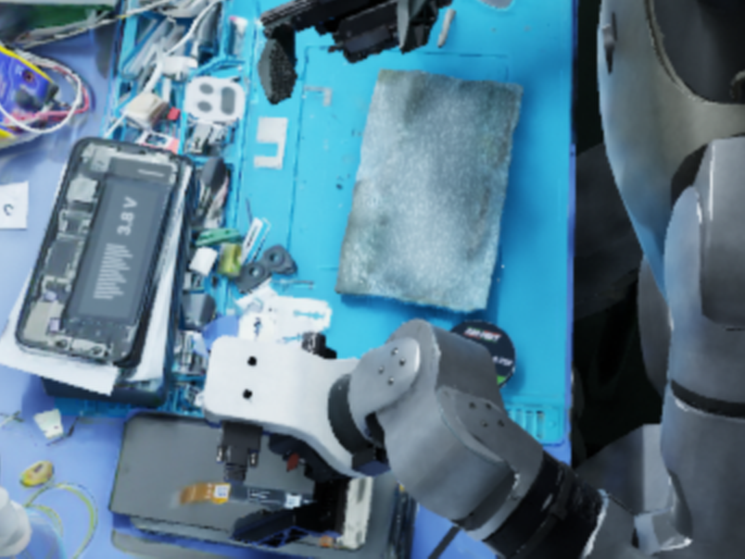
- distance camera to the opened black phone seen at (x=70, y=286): 4 ft
